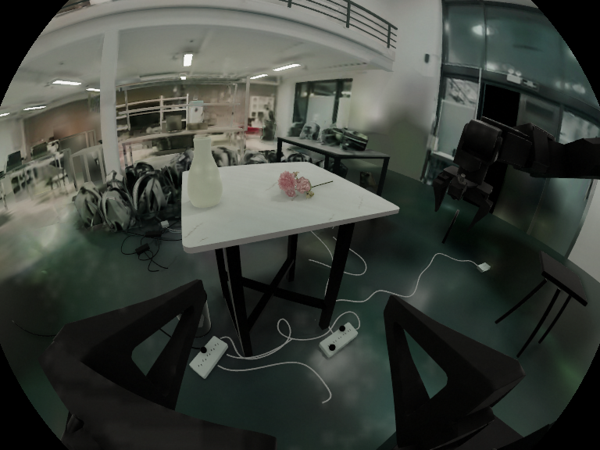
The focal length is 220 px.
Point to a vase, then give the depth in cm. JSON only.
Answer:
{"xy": [208, 184], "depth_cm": 58.1}

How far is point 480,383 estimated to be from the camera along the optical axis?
0.115 ft

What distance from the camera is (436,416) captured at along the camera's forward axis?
0.047 meters

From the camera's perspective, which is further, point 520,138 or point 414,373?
point 520,138

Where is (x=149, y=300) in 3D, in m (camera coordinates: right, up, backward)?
(-0.060, -0.030, -0.071)

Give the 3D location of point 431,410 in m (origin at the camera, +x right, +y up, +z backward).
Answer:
(0.048, -0.067, -0.050)

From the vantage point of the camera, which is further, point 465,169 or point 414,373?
point 465,169

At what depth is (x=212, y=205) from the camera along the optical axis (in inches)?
24.51

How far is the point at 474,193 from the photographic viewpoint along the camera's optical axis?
310mm

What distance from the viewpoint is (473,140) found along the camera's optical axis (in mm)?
281

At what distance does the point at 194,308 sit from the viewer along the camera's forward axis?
0.319 ft

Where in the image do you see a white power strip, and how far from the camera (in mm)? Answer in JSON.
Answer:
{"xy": [208, 360], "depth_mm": 830}

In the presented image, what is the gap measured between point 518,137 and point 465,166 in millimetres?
172

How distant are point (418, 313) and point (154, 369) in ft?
0.403

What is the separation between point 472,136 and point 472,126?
0.057 feet

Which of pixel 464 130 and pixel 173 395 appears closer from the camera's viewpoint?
pixel 173 395

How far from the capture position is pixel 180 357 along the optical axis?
3.18 inches

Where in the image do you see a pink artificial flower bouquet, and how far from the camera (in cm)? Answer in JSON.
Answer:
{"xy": [287, 185], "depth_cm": 70.7}

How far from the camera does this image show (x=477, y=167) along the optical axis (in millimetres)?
288

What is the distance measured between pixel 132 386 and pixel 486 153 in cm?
47.3
